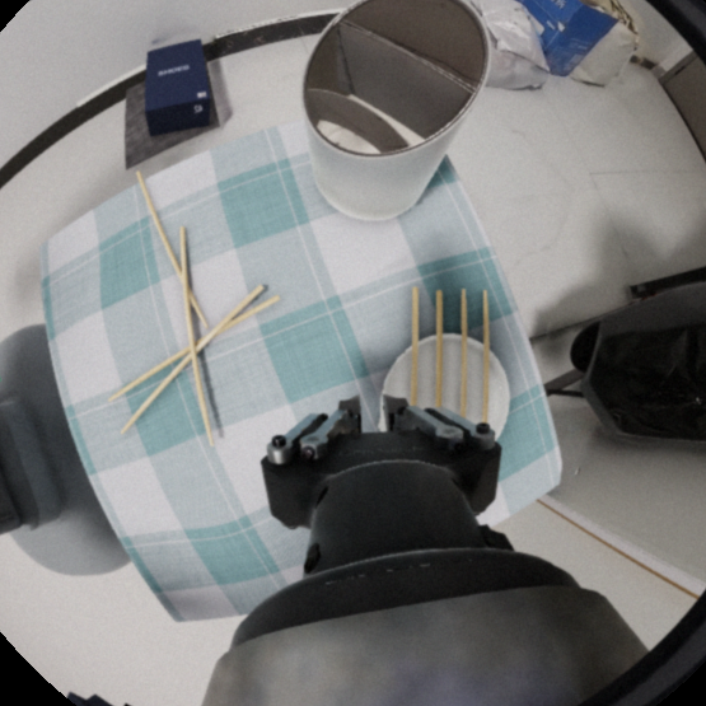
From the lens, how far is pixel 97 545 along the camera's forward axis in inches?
16.15

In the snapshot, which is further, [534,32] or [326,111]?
[534,32]

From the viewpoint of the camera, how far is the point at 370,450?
0.123m

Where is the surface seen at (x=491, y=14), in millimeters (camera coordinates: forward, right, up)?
(586, 454, 1126)

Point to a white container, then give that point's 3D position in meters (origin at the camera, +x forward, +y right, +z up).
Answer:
(411, 74), at (0.154, 0.036, 0.180)

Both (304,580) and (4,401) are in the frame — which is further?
(4,401)

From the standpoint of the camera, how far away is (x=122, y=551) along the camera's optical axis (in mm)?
434

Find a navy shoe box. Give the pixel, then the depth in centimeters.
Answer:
(177, 97), 55.3 centimeters

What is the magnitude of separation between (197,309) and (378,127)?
20.6 centimetres

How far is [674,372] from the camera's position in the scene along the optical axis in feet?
0.744

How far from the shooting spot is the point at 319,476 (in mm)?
105

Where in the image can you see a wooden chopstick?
[201, 397]

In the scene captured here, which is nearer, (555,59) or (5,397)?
(5,397)

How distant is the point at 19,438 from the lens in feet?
1.131

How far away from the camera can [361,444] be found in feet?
0.424

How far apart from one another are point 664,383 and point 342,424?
360 mm

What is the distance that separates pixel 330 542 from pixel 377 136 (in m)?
0.229

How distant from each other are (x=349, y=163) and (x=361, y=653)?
0.226 m

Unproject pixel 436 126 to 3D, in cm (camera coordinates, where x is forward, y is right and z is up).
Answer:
(18.6, 5.8, 16.0)

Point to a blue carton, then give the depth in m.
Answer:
(564, 40), 0.572 m

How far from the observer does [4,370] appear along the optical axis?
394mm
